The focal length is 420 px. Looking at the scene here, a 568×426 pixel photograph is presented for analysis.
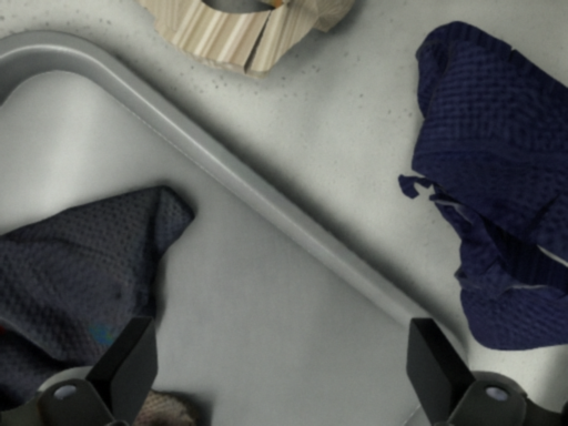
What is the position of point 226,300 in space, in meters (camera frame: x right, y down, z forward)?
(-0.041, 0.063, 0.305)

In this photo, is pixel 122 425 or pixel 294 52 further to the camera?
pixel 294 52

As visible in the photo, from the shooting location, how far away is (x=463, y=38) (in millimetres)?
248

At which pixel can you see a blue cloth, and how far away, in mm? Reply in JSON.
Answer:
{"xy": [510, 297], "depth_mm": 274}

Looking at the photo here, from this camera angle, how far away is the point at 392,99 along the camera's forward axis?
11.84 inches

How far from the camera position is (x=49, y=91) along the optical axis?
0.861 ft

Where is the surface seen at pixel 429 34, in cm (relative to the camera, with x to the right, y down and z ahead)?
(8.8, -10.8, 25.5)

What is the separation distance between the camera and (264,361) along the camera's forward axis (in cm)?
31.8

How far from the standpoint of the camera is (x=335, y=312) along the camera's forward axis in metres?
0.320

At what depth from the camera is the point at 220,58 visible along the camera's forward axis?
0.784 feet

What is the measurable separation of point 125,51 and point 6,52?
0.065 meters

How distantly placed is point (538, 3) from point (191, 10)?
0.249 meters

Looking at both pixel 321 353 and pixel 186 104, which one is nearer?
pixel 186 104

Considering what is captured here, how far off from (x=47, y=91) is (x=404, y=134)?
24.0 cm

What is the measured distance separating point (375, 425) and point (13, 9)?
0.390m

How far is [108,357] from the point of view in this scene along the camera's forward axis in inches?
4.53

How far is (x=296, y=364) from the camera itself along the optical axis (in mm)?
323

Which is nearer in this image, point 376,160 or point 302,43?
point 302,43
